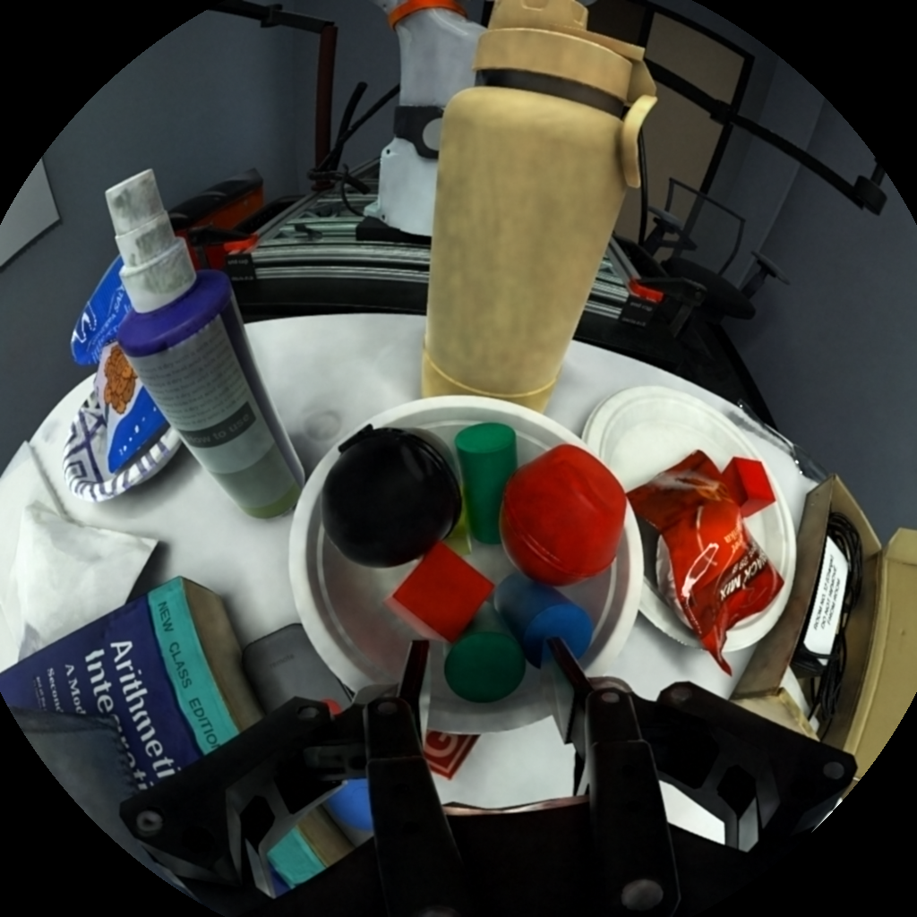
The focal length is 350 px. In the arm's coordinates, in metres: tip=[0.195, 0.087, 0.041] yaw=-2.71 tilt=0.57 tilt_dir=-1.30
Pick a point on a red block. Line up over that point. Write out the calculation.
Red block: pixel (444, 586)
Where the gripper would land: (470, 661)
Error right in the image ~ -0.016 m
Error up in the image ~ 0.027 m
Image right, in the arm's axes = (cos(yaw), sin(yaw)) = (cos(-2.71), sin(-2.71)) = (-0.908, -0.418)
Image up, in the arm's axes = (-sin(yaw), cos(yaw)) = (0.418, -0.908)
Move = error right * image right + error up * image up = -0.016 * (-0.908, -0.418) + 0.027 * (0.418, -0.908) = (0.026, -0.018) m
New position = tip + move = (0.195, 0.087) + (0.026, -0.018) = (0.221, 0.069) m
Distance to move = sqrt(0.026**2 + (-0.018)**2) = 0.032 m
Lined up before moving (within 0.02 m)? 0.032 >= 0.02, so no
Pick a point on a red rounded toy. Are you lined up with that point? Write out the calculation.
Red rounded toy: pixel (554, 536)
Where the gripper would land: (470, 661)
Error right in the image ~ 0.026 m
Error up in the image ~ 0.044 m
Image right, in the arm's axes = (cos(yaw), sin(yaw)) = (cos(-2.71), sin(-2.71)) = (-0.908, -0.418)
Image up, in the arm's axes = (-sin(yaw), cos(yaw)) = (0.418, -0.908)
Move = error right * image right + error up * image up = 0.026 * (-0.908, -0.418) + 0.044 * (0.418, -0.908) = (-0.005, -0.051) m
New position = tip + move = (0.195, 0.087) + (-0.005, -0.051) = (0.190, 0.036) m
Distance to move = sqrt((-0.005)**2 + (-0.051)**2) = 0.051 m
Lined up (within 0.02 m)? 0.051 >= 0.02, so no
